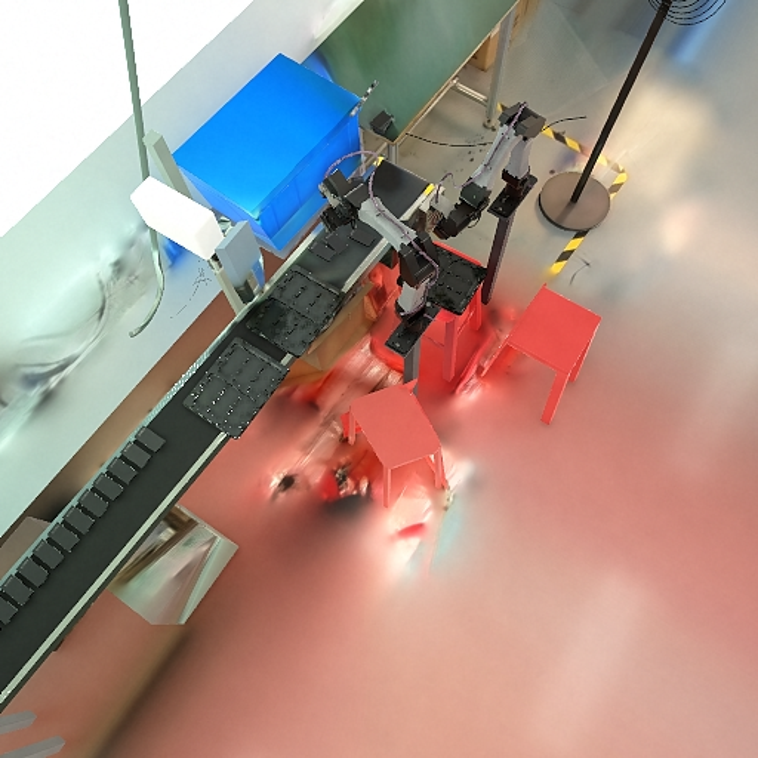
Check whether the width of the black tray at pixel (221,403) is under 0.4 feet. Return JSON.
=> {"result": false}
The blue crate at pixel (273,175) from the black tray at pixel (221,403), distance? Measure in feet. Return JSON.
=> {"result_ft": 2.6}
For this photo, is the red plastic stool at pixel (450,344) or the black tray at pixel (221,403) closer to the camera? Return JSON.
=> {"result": "black tray"}
